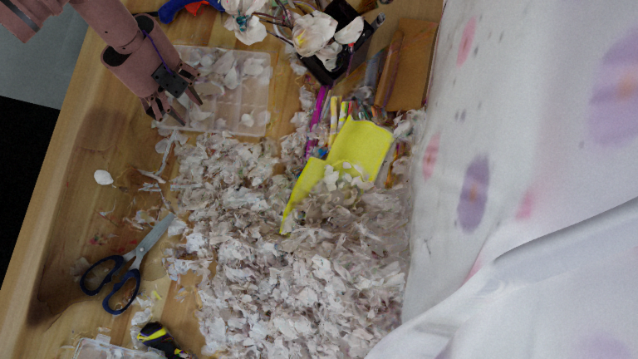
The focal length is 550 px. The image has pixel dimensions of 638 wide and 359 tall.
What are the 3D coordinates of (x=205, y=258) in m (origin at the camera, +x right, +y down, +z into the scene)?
(-0.184, 0.129, 0.897)

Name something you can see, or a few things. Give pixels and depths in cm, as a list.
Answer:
- yellow sheet (368, 156): 92.4 cm
- clear plastic box (229, 105): 94.6 cm
- brown rectangular slab (398, 84): 97.8 cm
- long thin purple strip (314, 127): 94.6 cm
- blue handled scissors (150, 241): 89.1 cm
- black vase (318, 39): 82.5 cm

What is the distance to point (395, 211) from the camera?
91.8 centimetres

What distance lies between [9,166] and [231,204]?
0.715 m

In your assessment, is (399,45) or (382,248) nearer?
(382,248)

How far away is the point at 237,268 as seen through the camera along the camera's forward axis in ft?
2.863

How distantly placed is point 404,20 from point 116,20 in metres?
0.534

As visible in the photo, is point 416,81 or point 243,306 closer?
point 243,306

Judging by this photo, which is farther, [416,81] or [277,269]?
[416,81]

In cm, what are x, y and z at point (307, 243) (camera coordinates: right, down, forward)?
(-1.7, 9.7, 82.9)

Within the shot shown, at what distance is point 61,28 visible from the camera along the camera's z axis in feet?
5.627

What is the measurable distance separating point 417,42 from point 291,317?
20.63 inches

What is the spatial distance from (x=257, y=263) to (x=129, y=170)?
0.873 ft

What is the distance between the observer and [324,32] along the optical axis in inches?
32.48

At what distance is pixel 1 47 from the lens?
1.687 meters

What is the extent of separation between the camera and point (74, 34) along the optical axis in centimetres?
171.3

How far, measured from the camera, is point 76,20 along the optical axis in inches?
67.80

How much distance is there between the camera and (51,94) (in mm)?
1674
